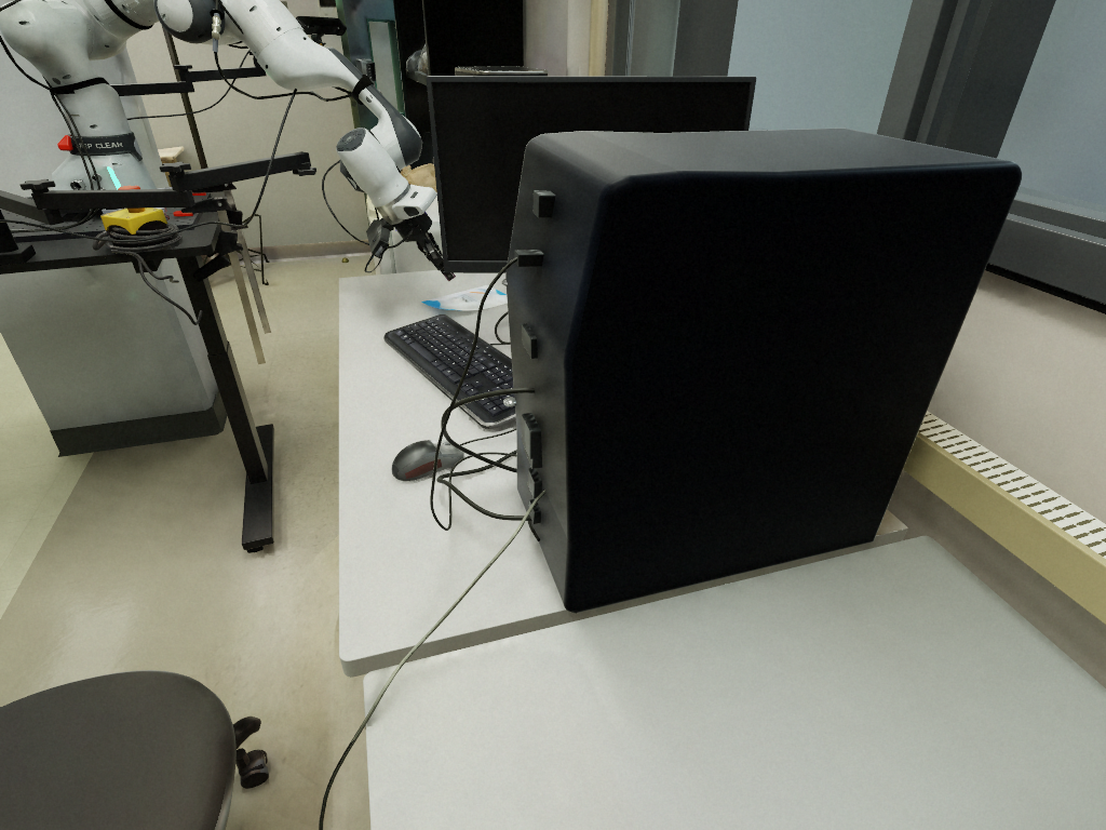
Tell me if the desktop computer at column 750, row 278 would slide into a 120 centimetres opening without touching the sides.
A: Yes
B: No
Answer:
A
